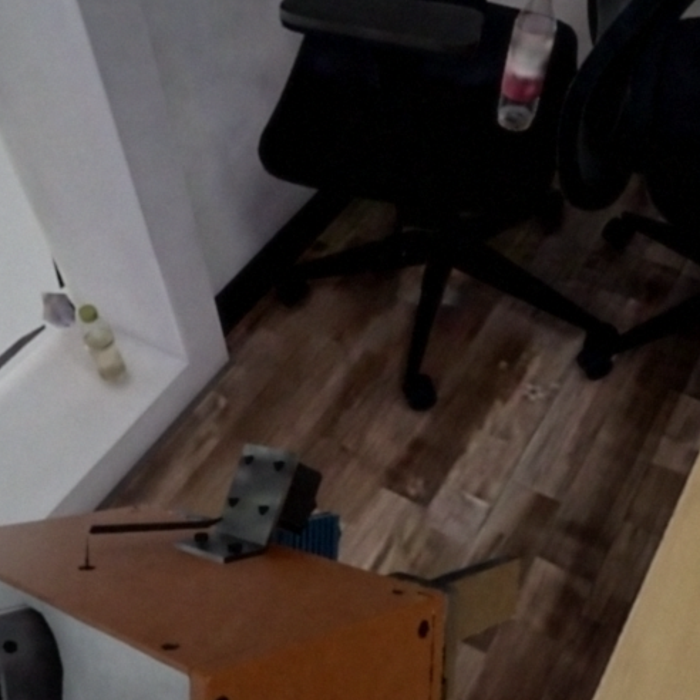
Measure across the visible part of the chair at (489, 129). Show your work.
Actual span ≈ 56.9 cm
Edges: (290, 71), (632, 172)
Apparent span = √((632 - 290)² + (172 - 71)²) = 357 px
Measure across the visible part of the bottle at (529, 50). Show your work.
Actual span ≈ 5.9 cm
Edges: (509, 45), (550, 55)
Apparent span = √((550 - 509)² + (55 - 45)²) = 42 px
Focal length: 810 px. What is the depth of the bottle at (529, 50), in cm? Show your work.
Distance from the camera = focal length · actual span / apparent span = 810 · 5.9 / 42 = 113.8 cm
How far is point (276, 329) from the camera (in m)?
1.63
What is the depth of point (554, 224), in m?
1.78
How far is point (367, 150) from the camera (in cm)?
120.1
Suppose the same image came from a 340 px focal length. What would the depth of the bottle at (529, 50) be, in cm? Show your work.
Distance from the camera = focal length · actual span / apparent span = 340 · 5.9 / 42 = 47.8 cm
